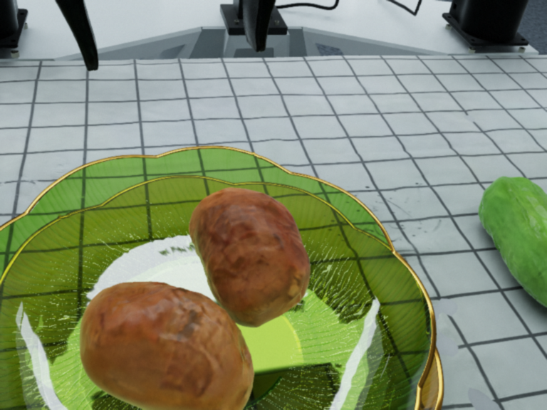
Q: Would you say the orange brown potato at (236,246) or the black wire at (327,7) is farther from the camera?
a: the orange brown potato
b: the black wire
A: b
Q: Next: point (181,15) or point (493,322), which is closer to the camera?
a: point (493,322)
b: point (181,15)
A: a
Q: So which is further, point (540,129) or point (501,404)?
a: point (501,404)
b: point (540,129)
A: b
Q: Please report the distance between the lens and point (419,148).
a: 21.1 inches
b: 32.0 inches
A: a
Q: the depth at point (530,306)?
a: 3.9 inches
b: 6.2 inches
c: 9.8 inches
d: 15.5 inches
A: d
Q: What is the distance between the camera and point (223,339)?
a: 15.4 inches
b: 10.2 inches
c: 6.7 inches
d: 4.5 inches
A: b
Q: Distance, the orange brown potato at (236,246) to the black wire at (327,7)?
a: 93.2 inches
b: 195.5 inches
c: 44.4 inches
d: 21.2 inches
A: d
